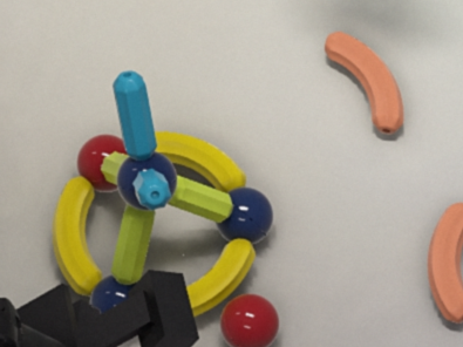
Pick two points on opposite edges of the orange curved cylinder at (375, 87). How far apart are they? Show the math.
Physical span ~ 7.2 cm
Opposite edges: (337, 31), (400, 125)
Span in pixels = sqrt((400 - 337)**2 + (125 - 31)**2) = 113 px
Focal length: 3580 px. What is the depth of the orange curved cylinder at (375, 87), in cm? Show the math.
Depth = focal length * physical span / span in pixels = 3580 * 7.2 / 113 = 228.1 cm
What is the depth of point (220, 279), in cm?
211.8
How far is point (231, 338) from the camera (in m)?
2.10
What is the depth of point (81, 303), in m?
2.01
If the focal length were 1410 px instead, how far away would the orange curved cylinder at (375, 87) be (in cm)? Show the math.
Depth = focal length * physical span / span in pixels = 1410 * 7.2 / 113 = 89.8 cm
